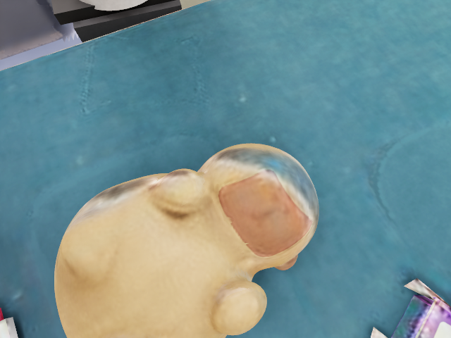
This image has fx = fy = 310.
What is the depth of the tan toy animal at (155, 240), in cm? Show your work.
True size: about 17.4 cm
Edge pixels: (61, 240), (309, 240)
Size in the image = 309 - 61 = 248 px
Depth = focal length * true size / size in the image = 310 * 17.4 / 248 = 21.8 cm
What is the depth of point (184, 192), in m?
0.220
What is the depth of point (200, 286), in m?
0.209
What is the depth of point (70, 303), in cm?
20.9
